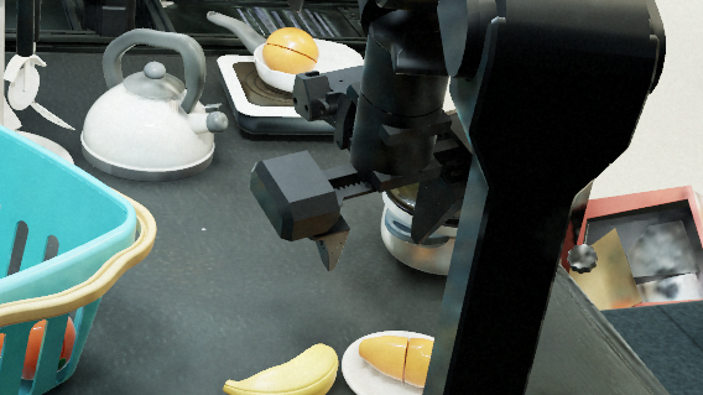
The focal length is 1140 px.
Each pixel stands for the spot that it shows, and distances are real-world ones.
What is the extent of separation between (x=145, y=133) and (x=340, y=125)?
325 mm

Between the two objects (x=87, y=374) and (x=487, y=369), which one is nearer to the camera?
(x=487, y=369)

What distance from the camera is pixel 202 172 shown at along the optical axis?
1104mm

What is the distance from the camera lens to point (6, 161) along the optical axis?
33.31 inches

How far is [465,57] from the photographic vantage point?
0.43m

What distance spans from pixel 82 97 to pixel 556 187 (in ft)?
2.74

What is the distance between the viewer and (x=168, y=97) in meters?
1.07

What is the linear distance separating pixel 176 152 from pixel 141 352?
26.5cm

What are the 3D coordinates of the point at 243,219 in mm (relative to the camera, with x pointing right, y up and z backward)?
(-97, -20, -1038)

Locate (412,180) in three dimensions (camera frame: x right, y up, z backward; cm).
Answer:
(4.2, 1.2, -77.8)

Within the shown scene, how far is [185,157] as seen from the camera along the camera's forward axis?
3.531 ft

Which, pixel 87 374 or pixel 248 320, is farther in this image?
pixel 248 320

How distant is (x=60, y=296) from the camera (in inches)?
27.47

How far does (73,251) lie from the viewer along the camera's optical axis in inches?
28.36

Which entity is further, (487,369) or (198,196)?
(198,196)

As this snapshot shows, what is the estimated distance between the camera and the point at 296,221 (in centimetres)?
74.6

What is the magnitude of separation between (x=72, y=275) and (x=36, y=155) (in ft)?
0.47
